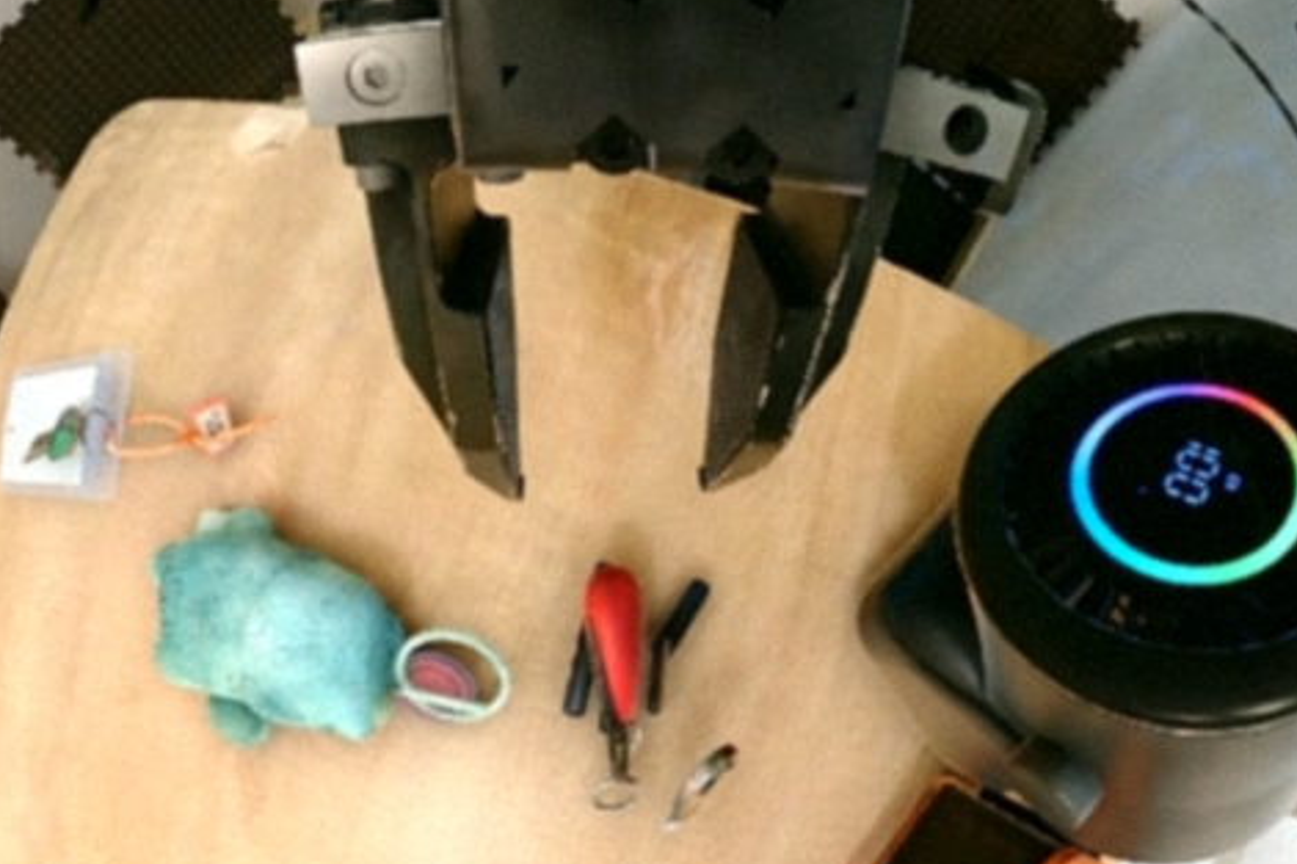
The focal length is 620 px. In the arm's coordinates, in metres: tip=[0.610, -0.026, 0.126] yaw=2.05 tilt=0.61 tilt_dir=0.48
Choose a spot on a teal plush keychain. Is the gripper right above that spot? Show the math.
Teal plush keychain: pixel (285, 633)
Spot straight below the gripper: (594, 517)
Error right in the image ≈ -0.101 m
Error up in the image ≈ -0.042 m
Image right, in the arm's axes = (cos(yaw), sin(yaw)) = (cos(2.05), sin(2.05)) = (-0.461, 0.887)
Image up, in the arm's axes = (-sin(yaw), cos(yaw)) = (-0.887, -0.461)
Move = error right * image right + error up * image up = -0.101 * (-0.461, 0.887) + (-0.042) * (-0.887, -0.461) = (0.084, -0.070) m
Target = tip + move = (0.610, -0.026) + (0.084, -0.070) = (0.694, -0.096) m
Distance to move = sqrt(0.084^2 + (-0.070)^2) = 0.109 m
Lined up (within 0.02 m)? 0.109 >= 0.02, so no
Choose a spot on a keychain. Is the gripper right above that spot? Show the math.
Keychain: pixel (70, 437)
Spot straight below the gripper: (594, 517)
Error right in the image ≈ -0.220 m
Error up in the image ≈ 0.026 m
Image right, in the arm's axes = (cos(yaw), sin(yaw)) = (cos(2.05), sin(2.05)) = (-0.461, 0.887)
Image up, in the arm's axes = (-sin(yaw), cos(yaw)) = (-0.887, -0.461)
Move = error right * image right + error up * image up = -0.220 * (-0.461, 0.887) + 0.026 * (-0.887, -0.461) = (0.078, -0.207) m
Target = tip + move = (0.610, -0.026) + (0.078, -0.207) = (0.688, -0.233) m
Distance to move = sqrt(0.078^2 + (-0.207)^2) = 0.221 m
Lined up (within 0.02 m)? 0.221 >= 0.02, so no
